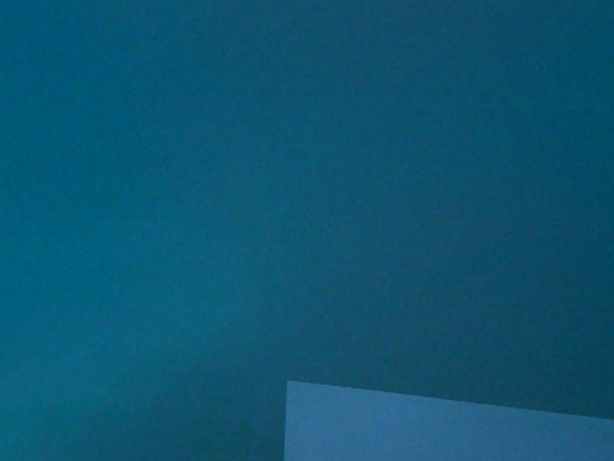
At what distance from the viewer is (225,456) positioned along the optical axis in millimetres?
148

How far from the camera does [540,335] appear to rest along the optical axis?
0.153 meters

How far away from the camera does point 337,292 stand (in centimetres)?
16.0

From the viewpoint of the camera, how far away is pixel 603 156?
168 mm

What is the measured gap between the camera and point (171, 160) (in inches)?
6.88

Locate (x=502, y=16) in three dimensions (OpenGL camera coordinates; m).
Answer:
(0.048, 0.053, -0.185)

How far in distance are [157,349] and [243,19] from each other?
8.6 centimetres

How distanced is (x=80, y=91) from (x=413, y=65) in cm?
8.1

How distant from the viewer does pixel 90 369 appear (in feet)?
0.513

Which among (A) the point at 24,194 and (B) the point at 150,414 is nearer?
(B) the point at 150,414

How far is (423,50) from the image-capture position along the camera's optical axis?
18.2cm

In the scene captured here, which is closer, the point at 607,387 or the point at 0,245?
the point at 607,387

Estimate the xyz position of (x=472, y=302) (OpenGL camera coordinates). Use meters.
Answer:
(0.035, -0.015, -0.157)

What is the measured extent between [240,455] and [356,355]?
31 millimetres

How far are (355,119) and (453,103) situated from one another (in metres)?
0.024

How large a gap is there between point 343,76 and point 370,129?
0.016 m

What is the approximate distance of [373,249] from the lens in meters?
0.163

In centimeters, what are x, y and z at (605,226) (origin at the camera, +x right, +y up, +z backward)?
(6.5, 0.1, -16.2)

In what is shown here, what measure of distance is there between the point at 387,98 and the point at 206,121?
0.043m

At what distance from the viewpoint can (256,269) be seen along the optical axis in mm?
163

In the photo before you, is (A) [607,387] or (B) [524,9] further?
(B) [524,9]
